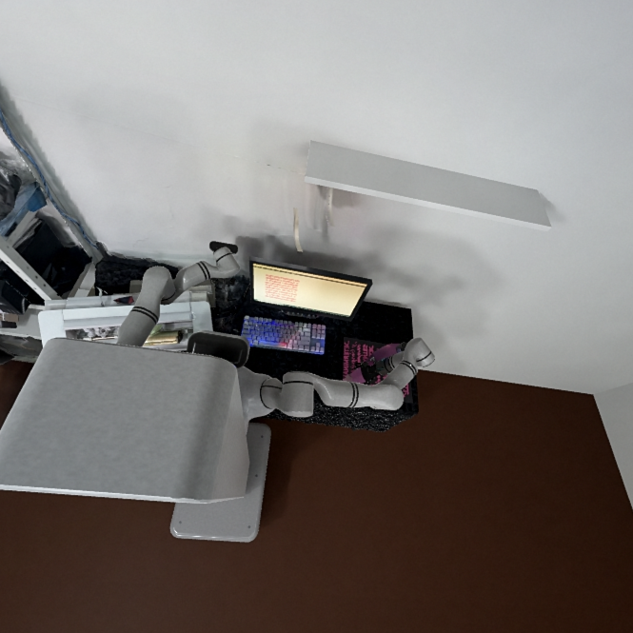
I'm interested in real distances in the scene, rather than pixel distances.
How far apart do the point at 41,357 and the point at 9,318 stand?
151.4 cm

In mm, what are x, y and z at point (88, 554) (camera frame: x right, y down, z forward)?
(-1104, 1156, 1510)

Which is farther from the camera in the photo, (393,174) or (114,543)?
(114,543)

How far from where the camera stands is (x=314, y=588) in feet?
5.22

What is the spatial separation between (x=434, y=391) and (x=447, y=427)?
9.91 inches

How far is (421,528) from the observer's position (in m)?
1.81

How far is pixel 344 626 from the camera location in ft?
5.04

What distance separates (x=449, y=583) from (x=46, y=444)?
2.17 m

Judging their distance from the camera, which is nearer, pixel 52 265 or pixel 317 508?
pixel 52 265

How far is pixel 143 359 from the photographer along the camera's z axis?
363 mm

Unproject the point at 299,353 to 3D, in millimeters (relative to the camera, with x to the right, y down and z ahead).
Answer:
(-73, 163, 1361)

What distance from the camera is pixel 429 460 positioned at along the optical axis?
2.01 metres

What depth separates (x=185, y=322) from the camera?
128.1 cm

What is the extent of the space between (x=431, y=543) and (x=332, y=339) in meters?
1.37

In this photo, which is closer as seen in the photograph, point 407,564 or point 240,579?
point 240,579

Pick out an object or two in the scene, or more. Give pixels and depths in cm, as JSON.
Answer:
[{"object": "black monitor", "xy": [322, 299], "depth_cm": 127.6}, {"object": "backlit keyboard", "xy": [305, 335], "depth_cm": 137.6}, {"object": "blue folders", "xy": [31, 201], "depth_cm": 106.0}]

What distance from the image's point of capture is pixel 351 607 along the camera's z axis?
1579 millimetres

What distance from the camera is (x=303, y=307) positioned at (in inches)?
53.22
